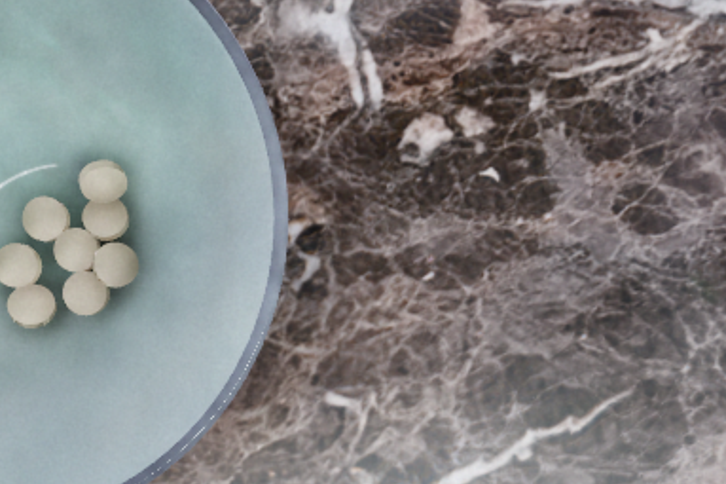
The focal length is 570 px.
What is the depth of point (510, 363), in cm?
17.3
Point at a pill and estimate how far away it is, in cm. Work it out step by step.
Location: (36, 221)
Endpoints: (23, 218), (69, 218)
Size in the image = 69 - 23 = 46 px
Physical size ≈ 1.2 cm
Depth = focal length · physical size / size in the image = 570 · 1.2 / 46 = 14.9 cm
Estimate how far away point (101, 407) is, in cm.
13.9
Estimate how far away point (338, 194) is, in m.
0.17
